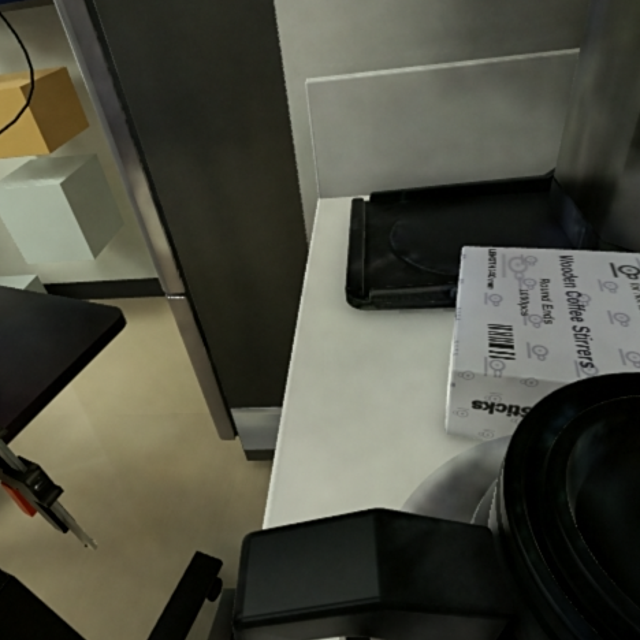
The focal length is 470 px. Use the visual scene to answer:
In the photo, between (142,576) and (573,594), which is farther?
(142,576)

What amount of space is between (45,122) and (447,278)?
4.559 feet

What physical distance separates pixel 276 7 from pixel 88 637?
1.266 meters

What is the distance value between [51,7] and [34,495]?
5.104 ft

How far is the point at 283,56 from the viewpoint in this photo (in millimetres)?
564

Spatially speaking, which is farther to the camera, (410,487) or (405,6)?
(405,6)

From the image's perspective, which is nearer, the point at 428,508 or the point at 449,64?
the point at 428,508

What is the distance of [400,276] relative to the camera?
472mm

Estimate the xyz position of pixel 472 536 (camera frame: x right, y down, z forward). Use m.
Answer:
(0.041, 0.058, 0.128)

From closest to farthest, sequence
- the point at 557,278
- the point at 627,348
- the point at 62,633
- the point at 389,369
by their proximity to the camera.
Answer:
the point at 627,348, the point at 557,278, the point at 389,369, the point at 62,633

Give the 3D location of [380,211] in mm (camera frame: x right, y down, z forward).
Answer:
(75, -135, 585)

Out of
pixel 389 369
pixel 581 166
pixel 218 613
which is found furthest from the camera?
pixel 581 166

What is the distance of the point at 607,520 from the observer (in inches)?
4.96

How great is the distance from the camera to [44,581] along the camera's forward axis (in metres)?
1.151

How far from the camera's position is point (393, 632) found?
0.120 m

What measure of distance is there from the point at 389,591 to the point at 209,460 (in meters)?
1.355

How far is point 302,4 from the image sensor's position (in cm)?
52.9

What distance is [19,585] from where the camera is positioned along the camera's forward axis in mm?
585

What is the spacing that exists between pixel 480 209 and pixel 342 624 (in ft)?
1.713

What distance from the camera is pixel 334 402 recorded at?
0.371 metres

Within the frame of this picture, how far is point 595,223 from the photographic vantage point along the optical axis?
437 millimetres

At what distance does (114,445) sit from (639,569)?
1.554 metres

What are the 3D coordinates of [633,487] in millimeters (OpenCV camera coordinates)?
(85, 46, 132)
